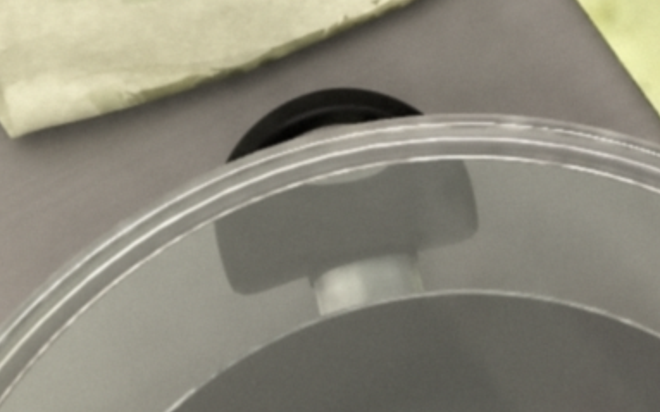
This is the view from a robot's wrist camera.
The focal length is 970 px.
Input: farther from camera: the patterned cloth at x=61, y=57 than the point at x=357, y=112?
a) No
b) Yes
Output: b
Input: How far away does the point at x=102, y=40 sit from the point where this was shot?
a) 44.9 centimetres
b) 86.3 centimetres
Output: a
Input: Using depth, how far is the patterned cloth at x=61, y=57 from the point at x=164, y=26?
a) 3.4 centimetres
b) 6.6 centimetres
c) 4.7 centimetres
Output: c
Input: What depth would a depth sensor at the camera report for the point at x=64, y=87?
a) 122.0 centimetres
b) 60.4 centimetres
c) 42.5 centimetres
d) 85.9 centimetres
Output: c
